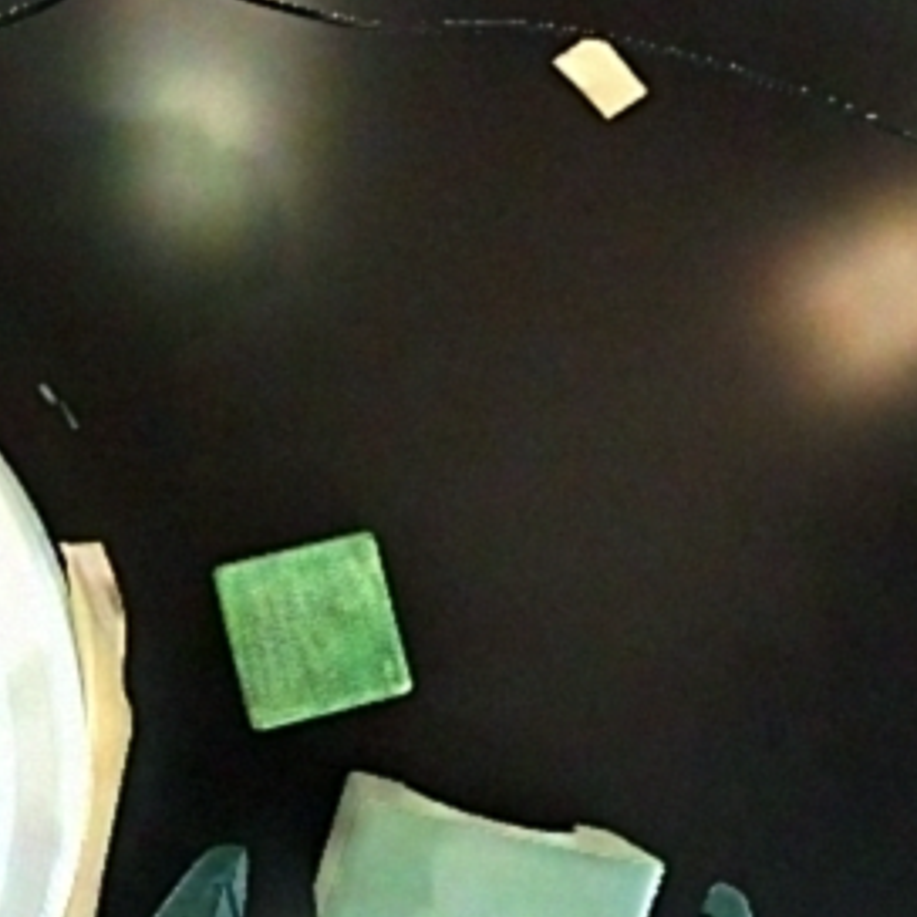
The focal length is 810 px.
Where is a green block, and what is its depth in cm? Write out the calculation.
Location: (321, 601)
Edges: (291, 549), (331, 710)
Span in the image = √((331 - 291)² + (710 - 549)²) = 166 px
Actual span ≈ 2.9 cm
Distance = focal length × actual span / span in the image = 810 × 2.9 / 166 = 14.2 cm
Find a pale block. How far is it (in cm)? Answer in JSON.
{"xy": [412, 871], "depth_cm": 13.5}
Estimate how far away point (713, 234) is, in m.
0.191
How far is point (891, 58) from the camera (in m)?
0.213
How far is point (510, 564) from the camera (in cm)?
17.4
